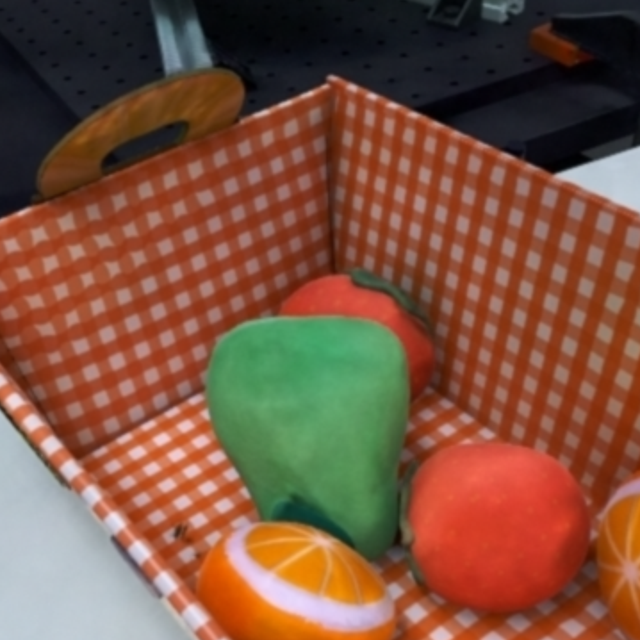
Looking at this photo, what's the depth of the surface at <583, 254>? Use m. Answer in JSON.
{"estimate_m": 0.300}
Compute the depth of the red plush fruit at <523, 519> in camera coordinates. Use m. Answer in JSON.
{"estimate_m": 0.263}
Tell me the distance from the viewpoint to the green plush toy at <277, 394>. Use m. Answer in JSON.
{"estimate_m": 0.281}
